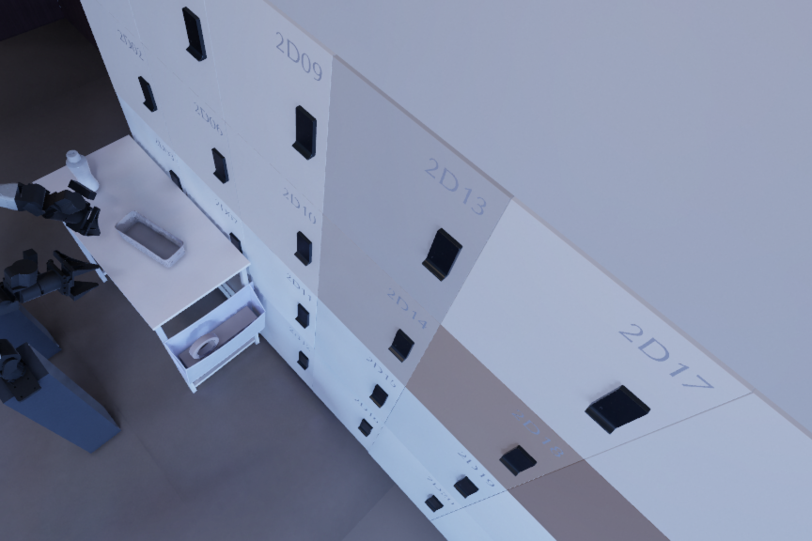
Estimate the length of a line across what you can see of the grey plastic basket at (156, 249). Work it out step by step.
Actual size ≈ 25.3 cm
Edges: (121, 219), (180, 257)
Size in the image = √((180 - 121)² + (257 - 219)²) = 70 px
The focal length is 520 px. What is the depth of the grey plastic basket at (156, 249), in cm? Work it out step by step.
Depth = focal length × actual size / size in the image = 520 × 25.3 / 70 = 187.9 cm
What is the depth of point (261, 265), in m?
1.84
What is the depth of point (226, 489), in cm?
217.9
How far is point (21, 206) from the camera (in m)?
1.50
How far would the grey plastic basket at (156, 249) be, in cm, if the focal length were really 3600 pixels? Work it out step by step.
Depth = focal length × actual size / size in the image = 3600 × 25.3 / 70 = 1301.1 cm
